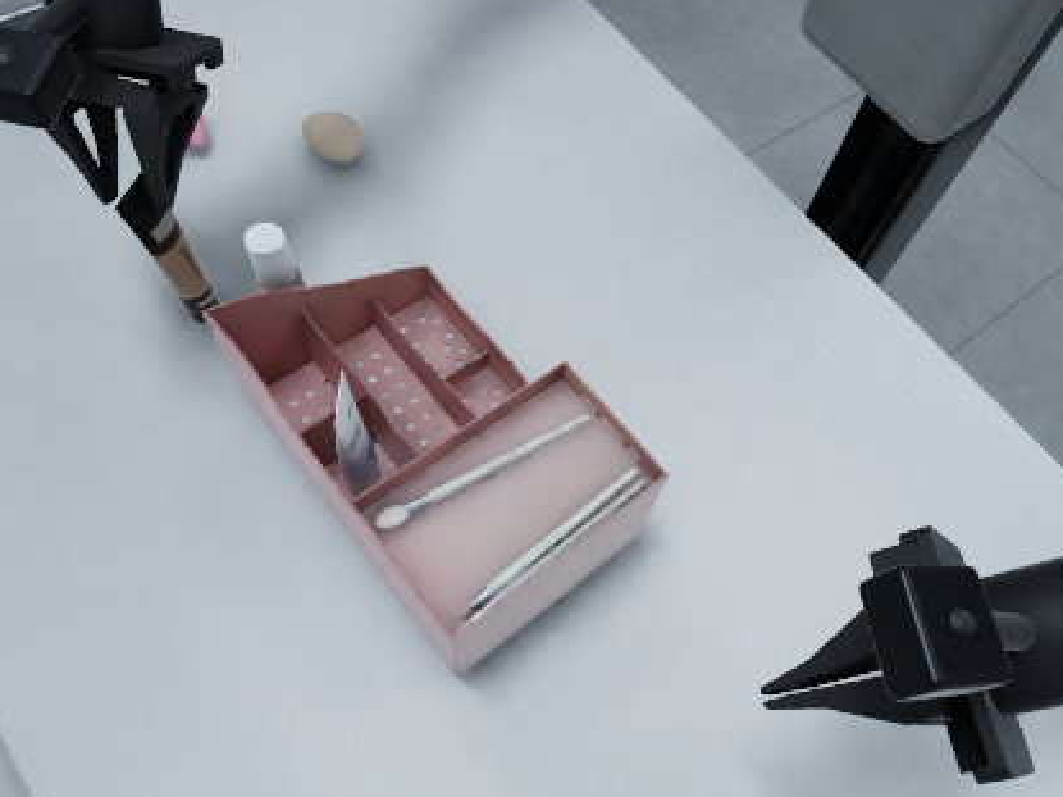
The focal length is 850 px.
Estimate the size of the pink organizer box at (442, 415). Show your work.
Real size ≈ 27.0 cm
Edges: (342, 281), (571, 587)
Size in pixels = √((571 − 342)² + (587 − 281)²) = 382 px
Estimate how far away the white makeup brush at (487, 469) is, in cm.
51.9
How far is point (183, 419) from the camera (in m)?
0.602
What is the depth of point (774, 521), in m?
0.631
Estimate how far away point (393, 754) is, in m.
0.525
